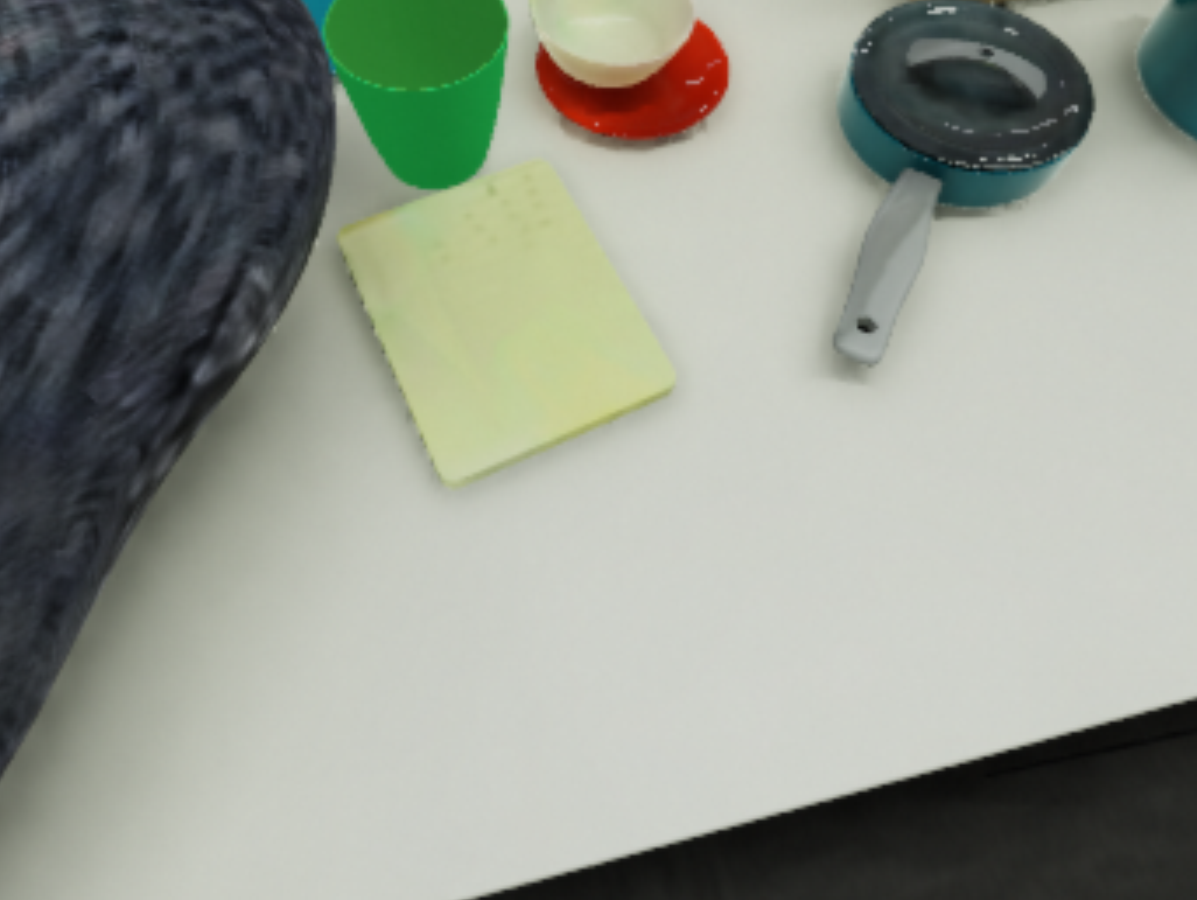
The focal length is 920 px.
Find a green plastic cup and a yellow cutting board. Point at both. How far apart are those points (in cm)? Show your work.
Green plastic cup: at (428, 127), depth ≈ 38.7 cm
Yellow cutting board: at (495, 383), depth ≈ 37.9 cm
Gap across the image ≈ 11.1 cm
Depth gap = 38.7 - 37.9 = 0.8 cm
Distance = √(gap across the image² + depth gap²) = √(11.1² + 0.8²) = 11.1 cm
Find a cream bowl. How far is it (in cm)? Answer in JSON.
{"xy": [635, 12], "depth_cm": 48.2}
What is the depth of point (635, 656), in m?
0.34
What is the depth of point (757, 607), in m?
0.34
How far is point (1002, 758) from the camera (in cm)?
102.6
